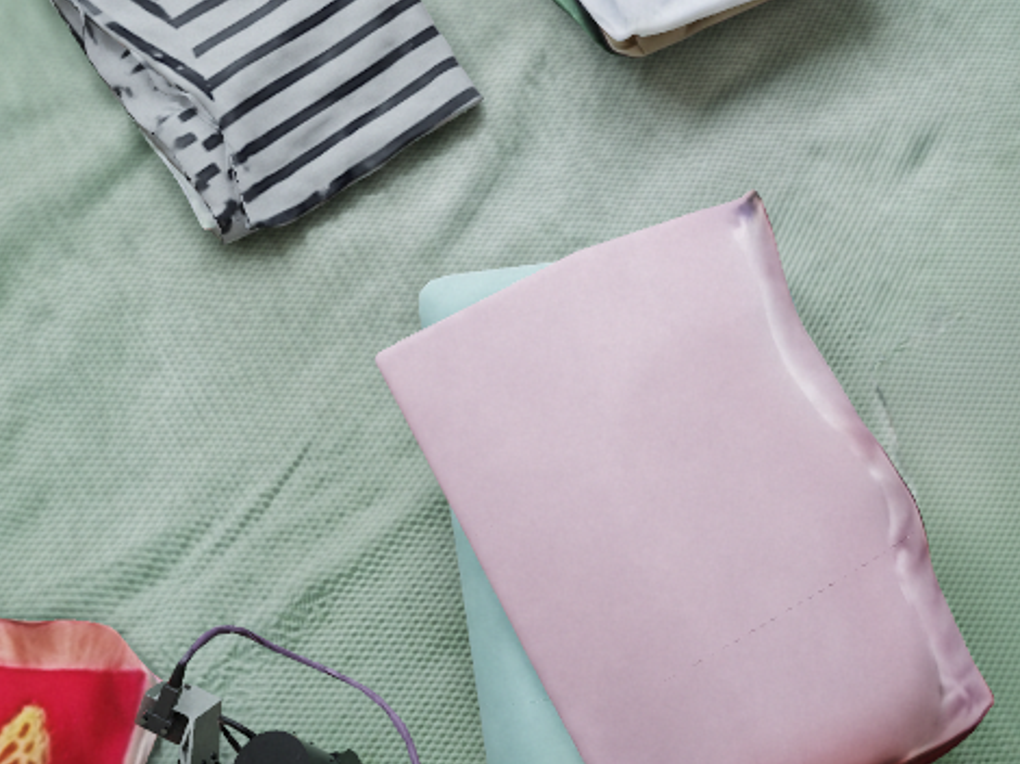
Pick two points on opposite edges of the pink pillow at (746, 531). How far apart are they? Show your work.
True size ≈ 30.0 cm
Endpoints: (523, 646), (889, 459)
Size in pixels = √((889 − 523)² + (646 − 459)²) = 411 px
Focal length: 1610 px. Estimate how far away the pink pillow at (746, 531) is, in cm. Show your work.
Distance from the camera = focal length × true size ÷ size in pixels = 1610 × 30.0 ÷ 411 = 117.5 cm
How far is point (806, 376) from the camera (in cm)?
120.4
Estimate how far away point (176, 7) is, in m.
1.37
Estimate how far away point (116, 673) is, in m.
1.23
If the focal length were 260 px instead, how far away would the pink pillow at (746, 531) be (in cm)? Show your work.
Distance from the camera = focal length × true size ÷ size in pixels = 260 × 30.0 ÷ 411 = 19.0 cm
